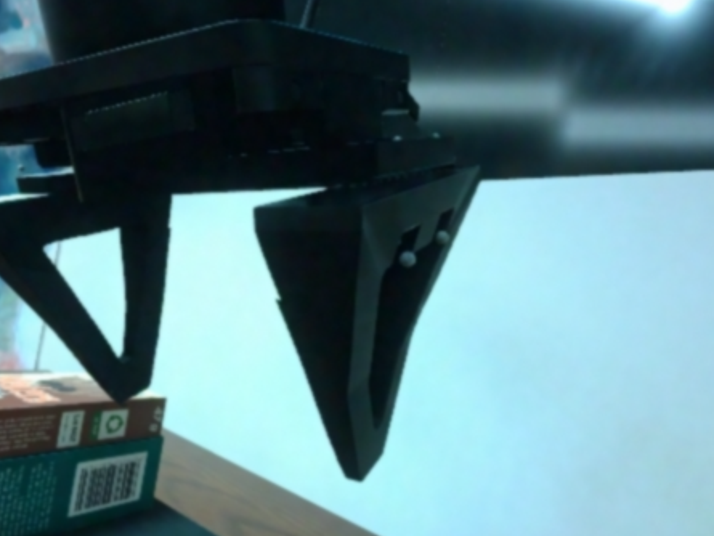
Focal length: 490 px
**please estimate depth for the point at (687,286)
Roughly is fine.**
44 centimeters

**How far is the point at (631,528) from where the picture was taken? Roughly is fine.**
43 centimeters

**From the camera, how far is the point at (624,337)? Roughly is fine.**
46 centimeters

